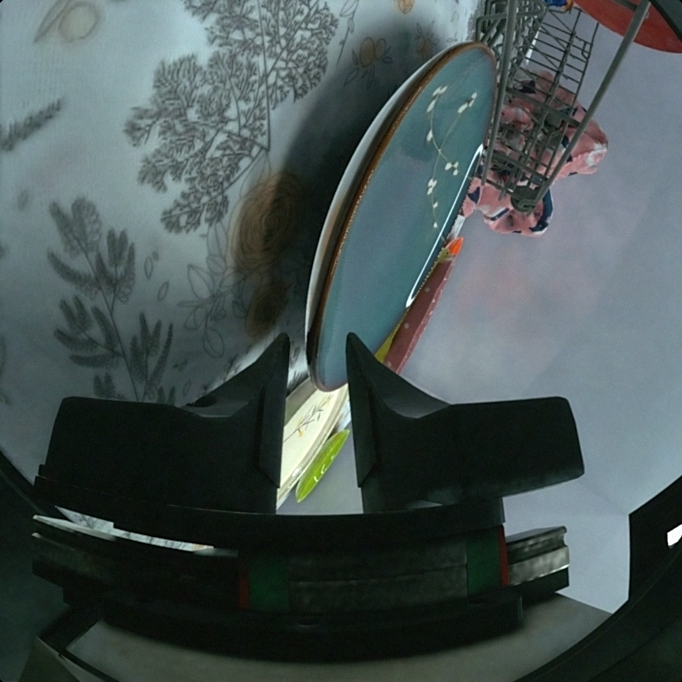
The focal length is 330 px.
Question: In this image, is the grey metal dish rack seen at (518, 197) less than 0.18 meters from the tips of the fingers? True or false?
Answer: False.

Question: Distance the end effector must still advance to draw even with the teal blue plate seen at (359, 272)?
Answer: About 0.051 meters.

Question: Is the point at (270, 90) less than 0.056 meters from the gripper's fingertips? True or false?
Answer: False.

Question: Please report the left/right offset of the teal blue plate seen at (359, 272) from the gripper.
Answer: 0.023 meters right.

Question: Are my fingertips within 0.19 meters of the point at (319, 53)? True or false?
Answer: True.

